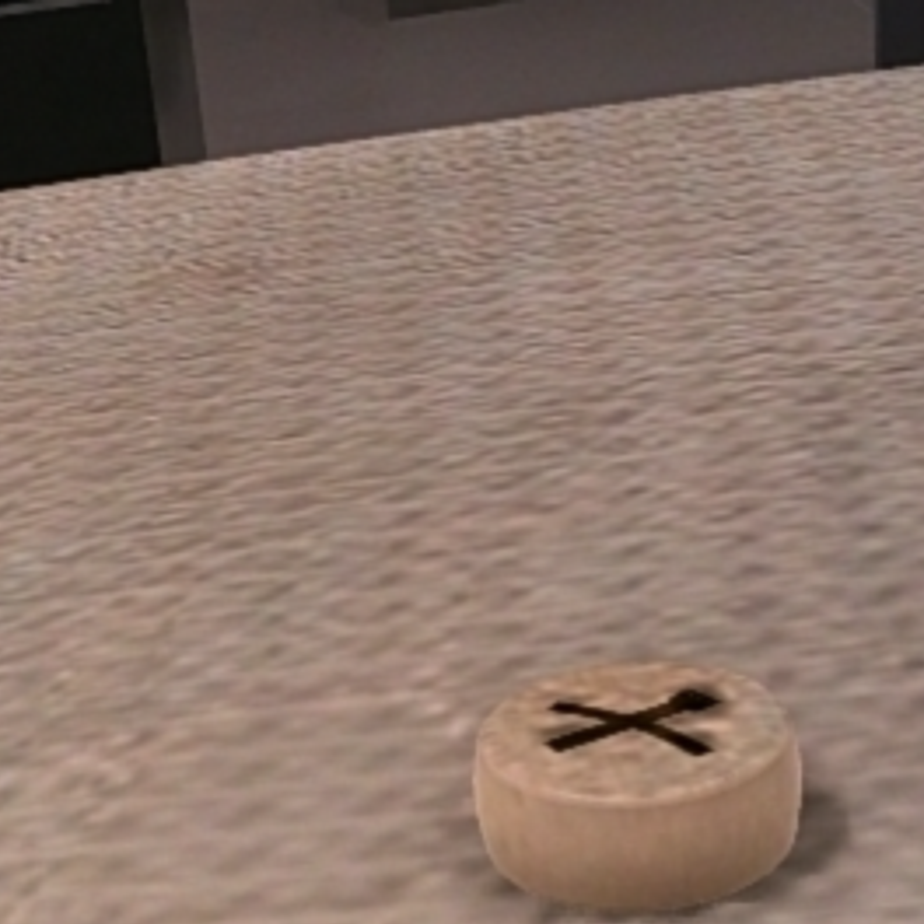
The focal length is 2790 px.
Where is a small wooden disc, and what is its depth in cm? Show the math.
Location: (712, 782)
Edge pixels: (476, 785), (801, 785)
Apparent size = 801 - 476 = 325 px
True size ≈ 2.5 cm
Distance from the camera = focal length * true size / apparent size = 2790 * 2.5 / 325 = 21.5 cm
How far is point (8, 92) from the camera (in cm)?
57.4
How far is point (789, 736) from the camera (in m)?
0.215
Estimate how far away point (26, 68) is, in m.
0.571
